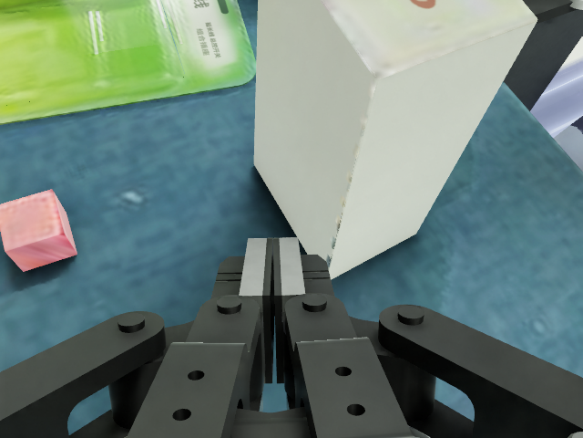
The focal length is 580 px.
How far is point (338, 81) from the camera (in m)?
0.255
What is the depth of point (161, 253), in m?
0.405
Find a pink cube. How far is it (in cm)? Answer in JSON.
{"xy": [44, 237], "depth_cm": 36.7}
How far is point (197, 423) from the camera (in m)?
0.077
